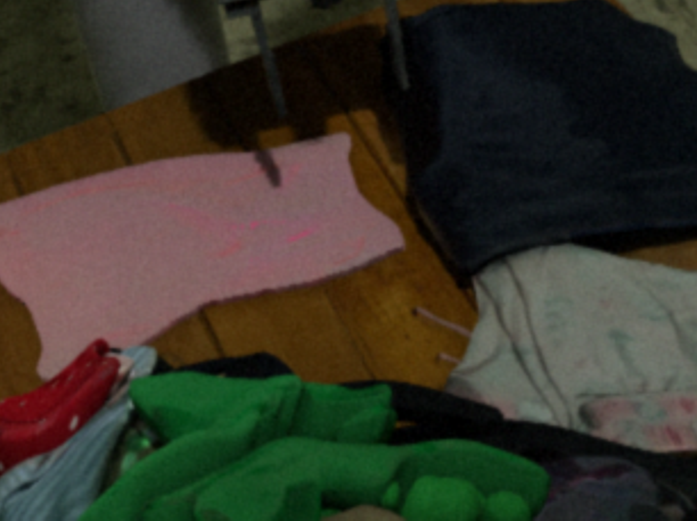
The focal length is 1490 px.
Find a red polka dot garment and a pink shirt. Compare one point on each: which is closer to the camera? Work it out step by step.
Red polka dot garment: at (51, 419), depth ≈ 73.9 cm
Pink shirt: at (87, 237), depth ≈ 127.0 cm
Depths: 73.9 < 127.0
Closer to the camera: red polka dot garment
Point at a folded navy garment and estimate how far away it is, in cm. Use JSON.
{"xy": [597, 89], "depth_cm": 128.3}
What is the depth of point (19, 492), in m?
0.708
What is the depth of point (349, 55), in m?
1.419
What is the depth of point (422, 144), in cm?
128.8
